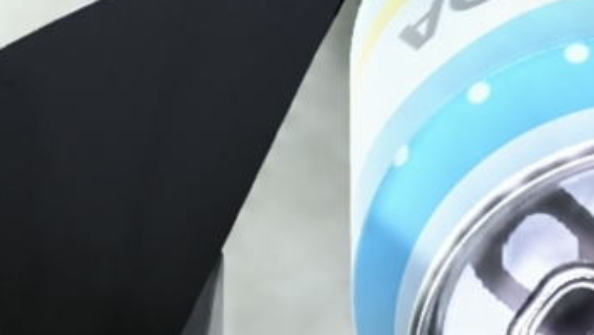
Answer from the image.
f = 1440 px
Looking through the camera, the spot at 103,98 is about 14 cm away.
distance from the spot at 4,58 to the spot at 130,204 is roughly 2 cm
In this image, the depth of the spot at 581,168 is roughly 15 cm.
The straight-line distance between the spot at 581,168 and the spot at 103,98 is 5 cm.
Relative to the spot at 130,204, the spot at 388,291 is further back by 3 cm.
